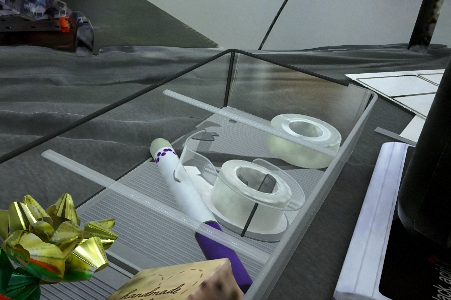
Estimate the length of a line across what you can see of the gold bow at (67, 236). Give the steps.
True span: about 4.3 cm
Edge pixels: (2, 242), (113, 232)
Apparent span = sqrt((113 - 2)^2 + (242 - 232)^2) = 111 px
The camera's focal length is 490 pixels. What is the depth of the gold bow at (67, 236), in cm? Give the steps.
Depth = focal length * true span / apparent span = 490 * 4.3 / 111 = 19.0 cm
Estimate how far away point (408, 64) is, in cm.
66.1
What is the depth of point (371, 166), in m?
0.372
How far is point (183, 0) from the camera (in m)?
1.497
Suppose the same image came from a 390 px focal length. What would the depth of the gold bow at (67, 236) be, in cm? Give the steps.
Depth = focal length * true span / apparent span = 390 * 4.3 / 111 = 15.1 cm
